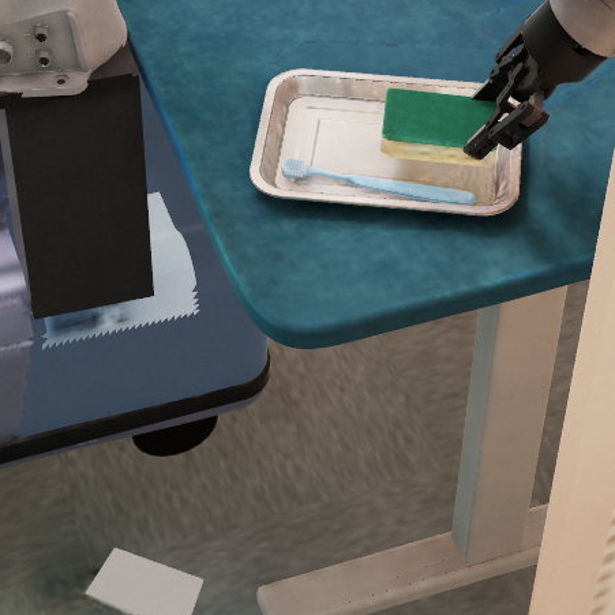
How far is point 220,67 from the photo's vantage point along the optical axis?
5.954 ft

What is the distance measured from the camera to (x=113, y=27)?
5.893ft

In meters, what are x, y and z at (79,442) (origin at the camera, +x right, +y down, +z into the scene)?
(-0.283, 0.168, 2.219)

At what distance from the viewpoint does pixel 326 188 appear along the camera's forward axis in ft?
5.556

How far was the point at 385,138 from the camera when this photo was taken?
5.443 feet

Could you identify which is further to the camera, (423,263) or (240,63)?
(240,63)

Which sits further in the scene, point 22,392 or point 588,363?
point 22,392

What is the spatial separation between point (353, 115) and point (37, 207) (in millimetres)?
372

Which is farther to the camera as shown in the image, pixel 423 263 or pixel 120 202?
pixel 120 202

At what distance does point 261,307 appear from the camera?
1592 millimetres

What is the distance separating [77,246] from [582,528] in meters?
1.072

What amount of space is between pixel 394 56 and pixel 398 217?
0.776 feet

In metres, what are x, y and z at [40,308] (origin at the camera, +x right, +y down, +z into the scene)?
(-0.303, 0.002, 2.015)

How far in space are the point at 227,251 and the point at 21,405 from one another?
600mm

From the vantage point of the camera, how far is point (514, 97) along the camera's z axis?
5.290 feet

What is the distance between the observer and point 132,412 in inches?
87.40

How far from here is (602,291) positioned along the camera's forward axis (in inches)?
33.24

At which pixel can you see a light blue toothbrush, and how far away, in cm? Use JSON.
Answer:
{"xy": [457, 195], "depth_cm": 167.7}
